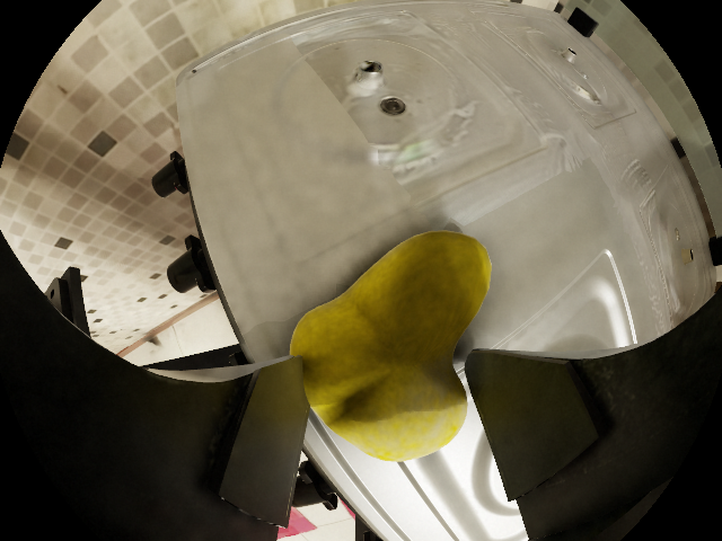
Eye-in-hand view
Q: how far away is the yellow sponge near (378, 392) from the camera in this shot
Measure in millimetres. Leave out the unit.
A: 87
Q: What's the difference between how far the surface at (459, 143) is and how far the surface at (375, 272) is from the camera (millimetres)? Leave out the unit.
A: 35
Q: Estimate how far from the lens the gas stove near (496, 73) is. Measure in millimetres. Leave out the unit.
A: 135
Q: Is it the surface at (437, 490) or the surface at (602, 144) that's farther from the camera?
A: surface at (602, 144)
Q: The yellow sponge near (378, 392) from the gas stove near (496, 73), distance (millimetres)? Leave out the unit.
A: 221
